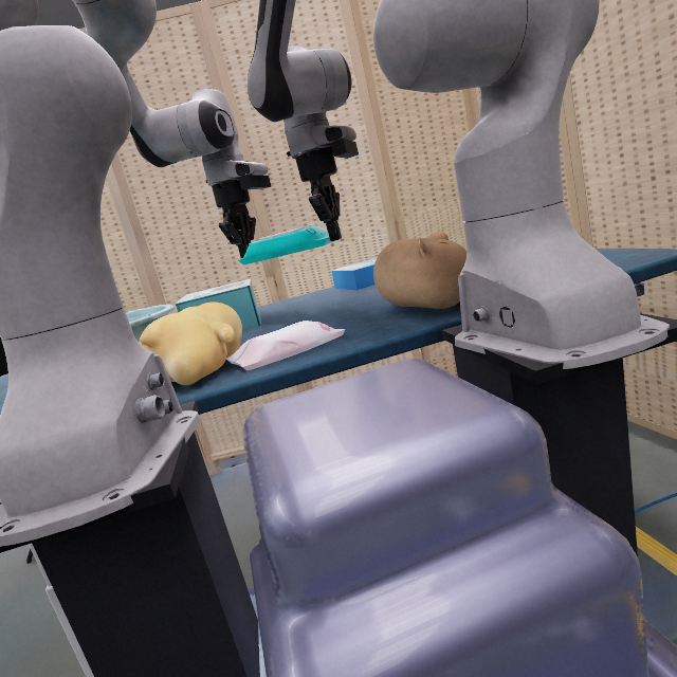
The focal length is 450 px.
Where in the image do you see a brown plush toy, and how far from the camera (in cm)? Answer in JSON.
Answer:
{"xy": [404, 276], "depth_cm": 74.5}

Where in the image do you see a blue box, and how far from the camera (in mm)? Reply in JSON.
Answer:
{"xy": [346, 278], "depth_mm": 1212}

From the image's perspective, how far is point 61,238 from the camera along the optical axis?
40.2 cm

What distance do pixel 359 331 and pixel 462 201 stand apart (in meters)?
0.293

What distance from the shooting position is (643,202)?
1257mm

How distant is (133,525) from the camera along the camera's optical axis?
17.32 inches

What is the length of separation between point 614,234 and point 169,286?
1.539 m

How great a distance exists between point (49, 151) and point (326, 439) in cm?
32.7

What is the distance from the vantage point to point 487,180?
1.571 ft

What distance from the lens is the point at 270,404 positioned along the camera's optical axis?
431 mm

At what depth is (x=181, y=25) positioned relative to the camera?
1557 mm

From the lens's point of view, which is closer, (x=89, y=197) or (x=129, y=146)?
(x=89, y=197)

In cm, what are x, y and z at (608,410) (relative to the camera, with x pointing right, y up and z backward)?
(31.4, -8.4, -52.7)

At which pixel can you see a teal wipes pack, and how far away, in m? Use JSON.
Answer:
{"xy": [291, 238], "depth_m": 0.927}

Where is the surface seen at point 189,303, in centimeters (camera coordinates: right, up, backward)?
(-31.8, 7.6, -97.1)

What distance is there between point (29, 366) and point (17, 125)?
20.0cm

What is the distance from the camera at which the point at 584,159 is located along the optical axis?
1.383 m

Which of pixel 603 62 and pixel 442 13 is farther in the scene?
pixel 603 62

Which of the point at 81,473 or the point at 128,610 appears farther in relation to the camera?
the point at 128,610

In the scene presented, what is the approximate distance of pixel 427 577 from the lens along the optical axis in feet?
0.934
